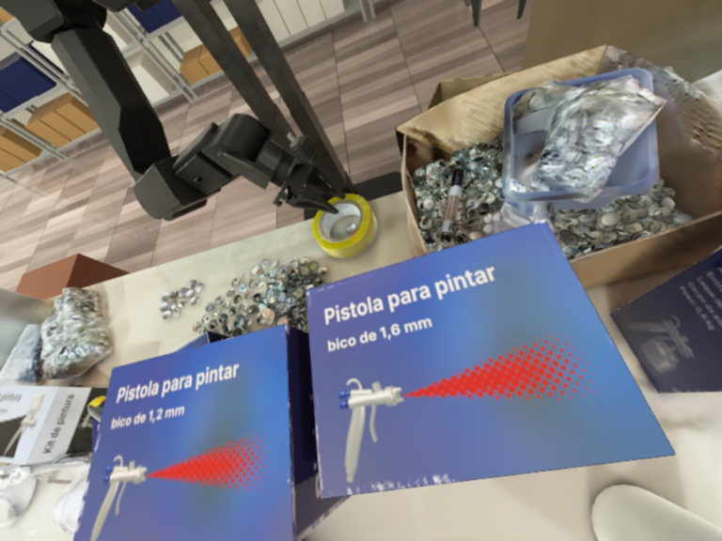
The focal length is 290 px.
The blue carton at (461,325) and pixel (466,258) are 0.044 meters apart.
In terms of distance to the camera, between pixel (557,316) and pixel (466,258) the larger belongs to pixel (466,258).
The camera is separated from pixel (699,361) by 0.266 meters.
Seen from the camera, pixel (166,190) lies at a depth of 0.533 meters.
